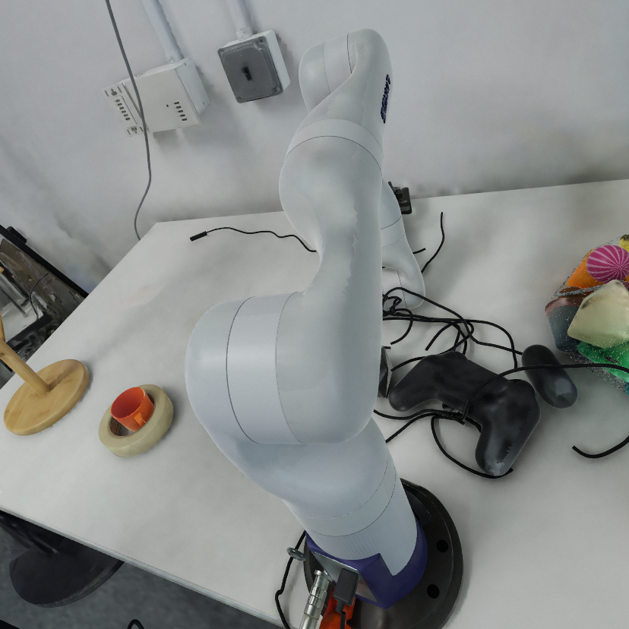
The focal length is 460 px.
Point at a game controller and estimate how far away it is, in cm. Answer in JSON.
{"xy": [503, 434], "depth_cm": 47.8}
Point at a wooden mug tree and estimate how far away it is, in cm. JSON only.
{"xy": [36, 393], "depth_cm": 85.1}
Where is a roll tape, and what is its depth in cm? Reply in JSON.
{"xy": [140, 438], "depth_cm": 66.5}
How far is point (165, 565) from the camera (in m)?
0.538
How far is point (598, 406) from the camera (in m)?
0.509
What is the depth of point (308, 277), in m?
0.869
